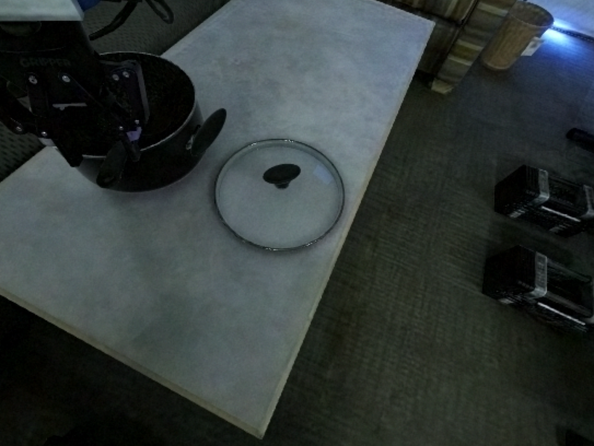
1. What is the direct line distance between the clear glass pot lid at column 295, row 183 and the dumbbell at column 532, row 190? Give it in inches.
Approximately 37.6 inches.
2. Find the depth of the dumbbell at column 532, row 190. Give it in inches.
Somewhere near 35.7 inches.
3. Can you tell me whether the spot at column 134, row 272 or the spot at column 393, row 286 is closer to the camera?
That would be the spot at column 134, row 272.
